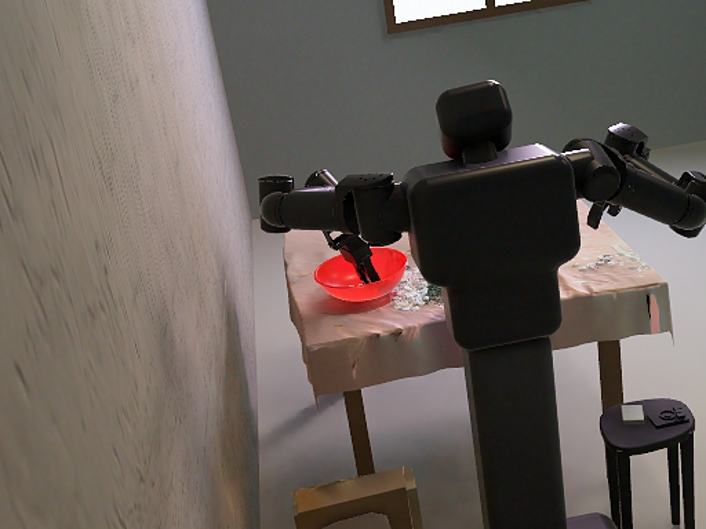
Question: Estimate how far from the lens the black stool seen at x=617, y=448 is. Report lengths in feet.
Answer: The black stool seen at x=617, y=448 is at a depth of 8.1 ft.

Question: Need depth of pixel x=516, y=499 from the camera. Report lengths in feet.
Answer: Pixel x=516, y=499 lies at roughly 7.3 ft from the camera.

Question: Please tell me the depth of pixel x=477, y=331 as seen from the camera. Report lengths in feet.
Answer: The range from the camera to pixel x=477, y=331 is 6.8 ft.

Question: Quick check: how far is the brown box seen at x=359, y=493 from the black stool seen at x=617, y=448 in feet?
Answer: distance from the brown box seen at x=359, y=493 to the black stool seen at x=617, y=448 is roughly 2.1 ft

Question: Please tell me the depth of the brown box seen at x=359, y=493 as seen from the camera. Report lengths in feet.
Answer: From where the picture was taken, the brown box seen at x=359, y=493 is about 8.0 ft away.

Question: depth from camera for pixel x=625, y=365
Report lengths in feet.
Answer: Measured from the camera, pixel x=625, y=365 is 11.8 ft away.

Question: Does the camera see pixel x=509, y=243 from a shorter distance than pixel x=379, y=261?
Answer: Yes.

